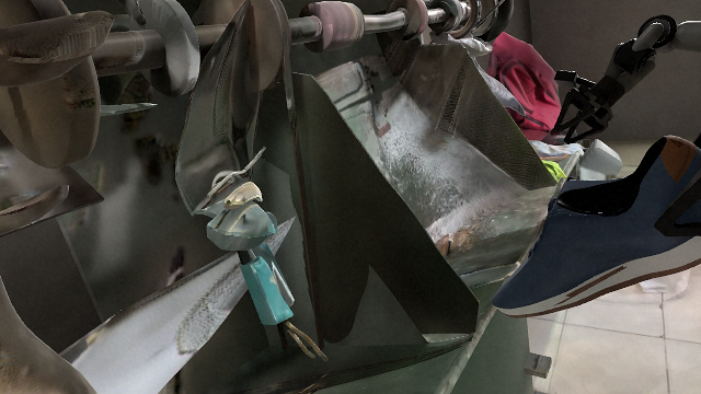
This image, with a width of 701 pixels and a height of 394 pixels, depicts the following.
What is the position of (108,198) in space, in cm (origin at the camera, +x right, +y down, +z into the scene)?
(-33.4, 0.2, 60.7)

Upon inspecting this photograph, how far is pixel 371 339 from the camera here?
68.2 centimetres

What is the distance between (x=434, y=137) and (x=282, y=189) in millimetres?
553

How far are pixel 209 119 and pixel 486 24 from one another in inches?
37.43

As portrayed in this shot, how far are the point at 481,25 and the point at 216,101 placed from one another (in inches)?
36.87

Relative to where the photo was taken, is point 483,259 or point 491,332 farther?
point 491,332

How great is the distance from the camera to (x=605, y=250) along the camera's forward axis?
1.343 feet

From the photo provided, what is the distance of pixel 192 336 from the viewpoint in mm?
598

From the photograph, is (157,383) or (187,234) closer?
(157,383)

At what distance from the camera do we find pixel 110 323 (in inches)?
22.35

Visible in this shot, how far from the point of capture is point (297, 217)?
67.6 cm

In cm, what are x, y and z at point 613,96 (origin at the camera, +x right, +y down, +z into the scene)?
(54.0, -20.6, 89.9)

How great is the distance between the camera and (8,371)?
0.21 metres

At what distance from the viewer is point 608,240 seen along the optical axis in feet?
1.31

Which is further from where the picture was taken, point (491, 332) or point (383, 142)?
point (383, 142)

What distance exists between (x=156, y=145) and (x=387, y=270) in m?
0.39

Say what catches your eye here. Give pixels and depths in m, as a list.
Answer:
- blue sneaker (592, 255): 0.421 m
- pink sanding drum (346, 30): 0.693 m

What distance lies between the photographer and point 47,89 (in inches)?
13.52
